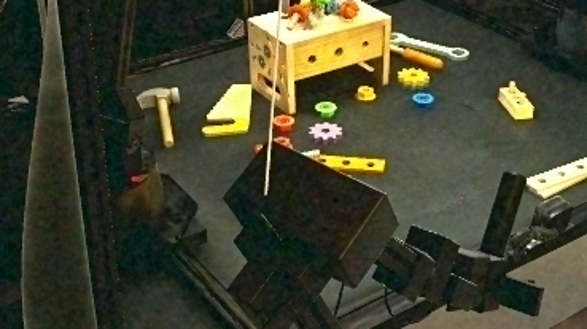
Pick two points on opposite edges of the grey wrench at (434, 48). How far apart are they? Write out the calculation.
Actual size ≈ 15.0 cm
Edges: (394, 38), (469, 57)
Apparent size = sqrt((469 - 394)^2 + (57 - 38)^2) = 77 px
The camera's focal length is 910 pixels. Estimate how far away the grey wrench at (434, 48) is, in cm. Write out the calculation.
Distance = focal length * actual size / apparent size = 910 * 15.0 / 77 = 177.3 cm
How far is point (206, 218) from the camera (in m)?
1.22
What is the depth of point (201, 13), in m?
1.68
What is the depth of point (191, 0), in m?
1.66
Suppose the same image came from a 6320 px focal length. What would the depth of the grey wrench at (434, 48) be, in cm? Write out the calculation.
Distance = focal length * actual size / apparent size = 6320 * 15.0 / 77 = 1231.2 cm
